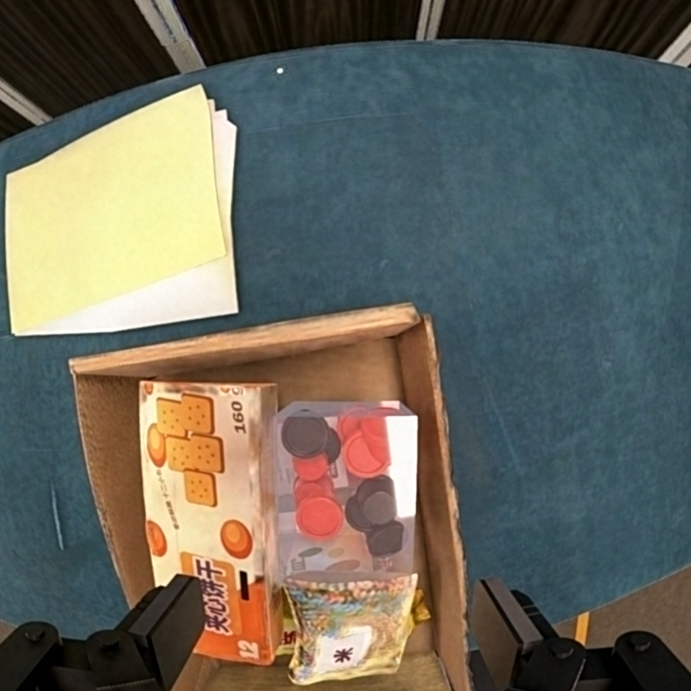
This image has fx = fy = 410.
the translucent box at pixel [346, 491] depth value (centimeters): 22
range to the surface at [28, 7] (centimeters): 34
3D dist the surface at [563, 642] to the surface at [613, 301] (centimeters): 40
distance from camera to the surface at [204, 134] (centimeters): 37
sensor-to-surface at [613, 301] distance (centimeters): 37
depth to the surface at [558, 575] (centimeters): 36
